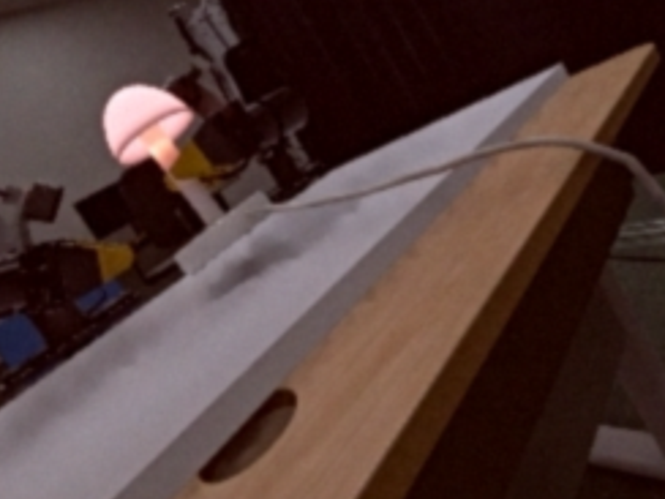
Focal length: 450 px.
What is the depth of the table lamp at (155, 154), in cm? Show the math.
Actual span: about 19.0 cm
Edge pixels: (109, 101), (233, 242)
Span in pixels = sqrt((233 - 109)^2 + (242 - 101)^2) = 188 px
Depth = focal length * actual span / span in pixels = 450 * 19.0 / 188 = 45.5 cm
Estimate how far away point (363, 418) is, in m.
0.181
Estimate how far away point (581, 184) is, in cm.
30.0
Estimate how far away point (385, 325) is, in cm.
24.2
